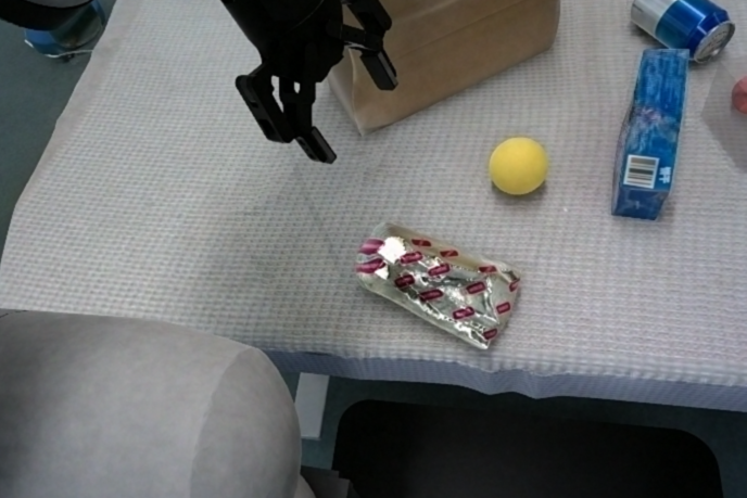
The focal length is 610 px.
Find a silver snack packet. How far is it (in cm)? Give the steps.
Location: (476, 307)
Edge pixels: (367, 242), (510, 313)
Apparent size = √((510 - 367)² + (313 - 242)²) = 160 px
Real size ≈ 16.0 cm
Depth = focal length · real size / apparent size = 610 · 16.0 / 160 = 61.0 cm
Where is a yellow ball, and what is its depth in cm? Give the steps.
Location: (528, 167)
Edge pixels: (489, 166), (548, 166)
Apparent size = 548 - 489 = 59 px
Real size ≈ 6.1 cm
Depth = focal length · real size / apparent size = 610 · 6.1 / 59 = 63.1 cm
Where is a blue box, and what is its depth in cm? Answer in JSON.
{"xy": [654, 138], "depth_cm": 64.1}
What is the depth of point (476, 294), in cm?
59.4
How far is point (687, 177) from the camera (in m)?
0.67
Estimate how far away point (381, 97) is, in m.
0.75
